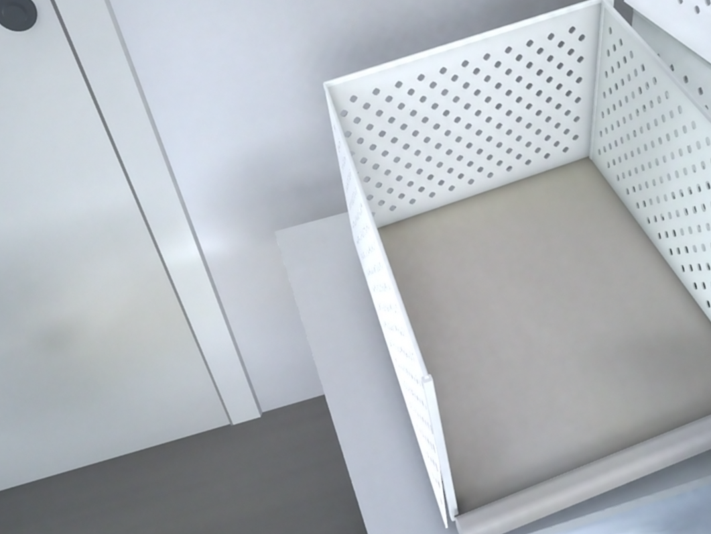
Prompt: Let me know the depth of the basket at (581,400). Answer in centimetres.
Response: 74 cm

Prompt: Let me know the depth of the spot at (267,488). Answer in centimetres.
Response: 157 cm

Prompt: Let me know the depth of the spot at (380,104). Answer in centimetres.
Response: 84 cm

Prompt: Let me know the depth of the spot at (195,523). Answer in centimetres.
Response: 154 cm

Prompt: Let me know the depth of the spot at (161,322). Answer in centimetres.
Response: 145 cm

